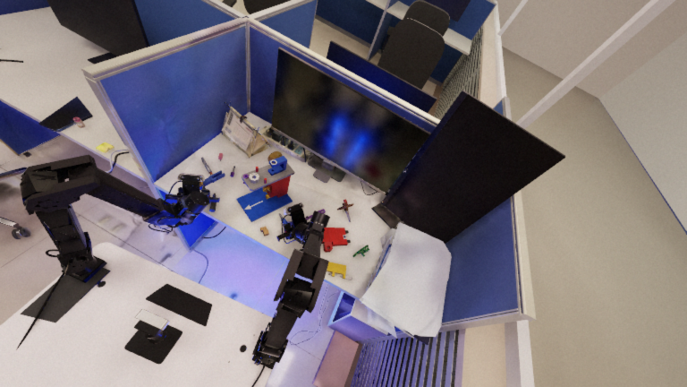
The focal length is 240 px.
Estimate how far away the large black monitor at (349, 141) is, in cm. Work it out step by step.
Actual size ≈ 60.9 cm
Opposite edges: (273, 98), (401, 171)
Size in the image = √((401 − 273)² + (171 − 98)²) = 147 px
Distance = focal length × actual size / size in the image = 240 × 60.9 / 147 = 99.4 cm
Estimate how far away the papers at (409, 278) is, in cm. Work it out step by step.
Actual size ≈ 25.6 cm
Opposite edges: (383, 265), (444, 297)
Size in the image = √((444 − 383)² + (297 − 265)²) = 69 px
Distance = focal length × actual size / size in the image = 240 × 25.6 / 69 = 89.0 cm
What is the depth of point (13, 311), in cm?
114.2
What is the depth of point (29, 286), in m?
1.205
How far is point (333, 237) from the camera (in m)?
1.012
